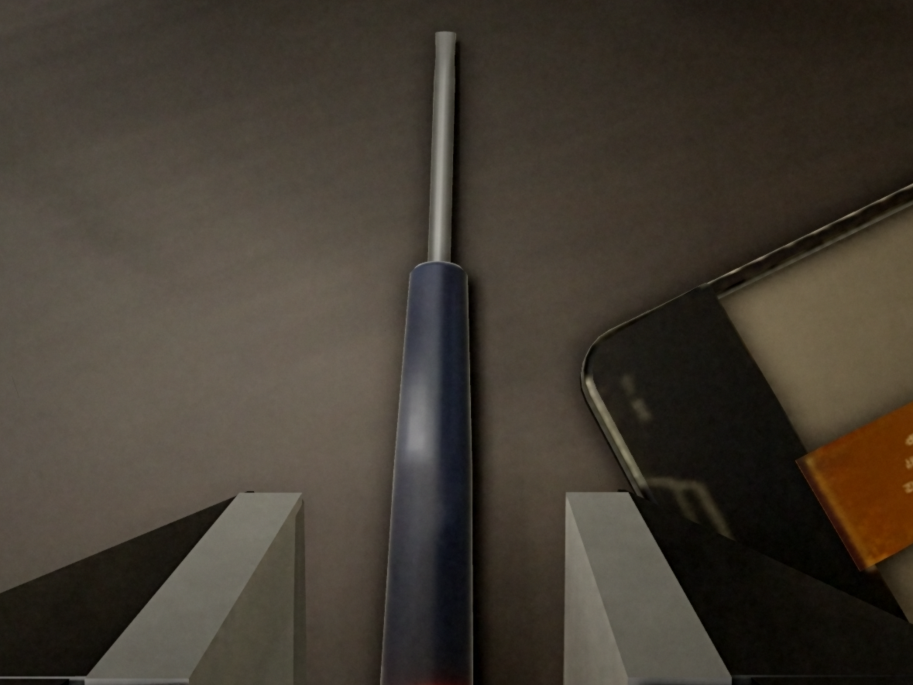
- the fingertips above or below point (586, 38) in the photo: Below.
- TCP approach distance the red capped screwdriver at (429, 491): 3.8 cm.
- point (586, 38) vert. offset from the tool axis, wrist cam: Up: 7.0 cm.
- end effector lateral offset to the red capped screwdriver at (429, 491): Left: 0.2 cm.
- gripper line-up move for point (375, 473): Left: 1.1 cm, up: 0.1 cm.
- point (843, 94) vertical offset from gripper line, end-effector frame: Up: 6.0 cm.
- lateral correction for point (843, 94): Right.
